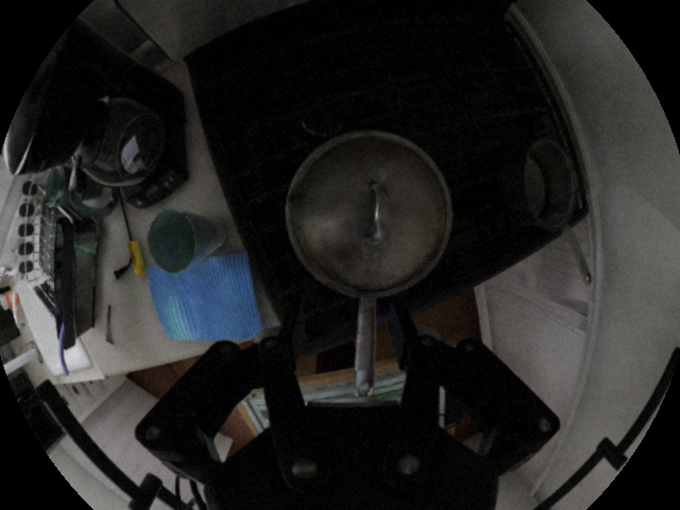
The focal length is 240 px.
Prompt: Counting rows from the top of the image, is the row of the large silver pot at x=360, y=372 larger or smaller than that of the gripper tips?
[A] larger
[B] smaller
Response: A

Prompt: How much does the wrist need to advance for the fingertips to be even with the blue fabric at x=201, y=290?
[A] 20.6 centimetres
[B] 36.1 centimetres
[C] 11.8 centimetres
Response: A

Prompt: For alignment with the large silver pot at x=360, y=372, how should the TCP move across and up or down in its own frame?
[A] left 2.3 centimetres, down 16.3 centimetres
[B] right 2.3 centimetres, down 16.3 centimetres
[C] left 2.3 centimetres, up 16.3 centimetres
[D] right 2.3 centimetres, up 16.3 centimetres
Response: B

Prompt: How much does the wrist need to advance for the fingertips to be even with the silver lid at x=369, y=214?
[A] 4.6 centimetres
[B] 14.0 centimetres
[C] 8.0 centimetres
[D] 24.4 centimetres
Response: B

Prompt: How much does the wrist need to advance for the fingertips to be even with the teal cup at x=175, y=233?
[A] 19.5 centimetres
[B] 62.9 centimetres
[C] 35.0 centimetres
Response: A

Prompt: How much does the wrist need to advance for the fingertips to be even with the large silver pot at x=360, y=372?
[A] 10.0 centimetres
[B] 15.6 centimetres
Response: A

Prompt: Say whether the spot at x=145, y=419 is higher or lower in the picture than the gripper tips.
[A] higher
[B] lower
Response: B

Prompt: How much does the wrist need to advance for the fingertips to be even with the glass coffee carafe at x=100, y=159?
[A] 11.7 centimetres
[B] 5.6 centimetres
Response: A

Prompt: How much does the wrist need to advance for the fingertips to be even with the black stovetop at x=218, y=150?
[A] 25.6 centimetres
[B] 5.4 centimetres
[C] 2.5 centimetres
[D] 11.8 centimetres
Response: A

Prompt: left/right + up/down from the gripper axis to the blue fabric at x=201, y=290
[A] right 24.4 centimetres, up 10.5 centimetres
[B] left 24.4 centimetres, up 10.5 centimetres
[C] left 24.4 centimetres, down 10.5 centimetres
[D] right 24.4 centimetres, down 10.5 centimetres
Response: C

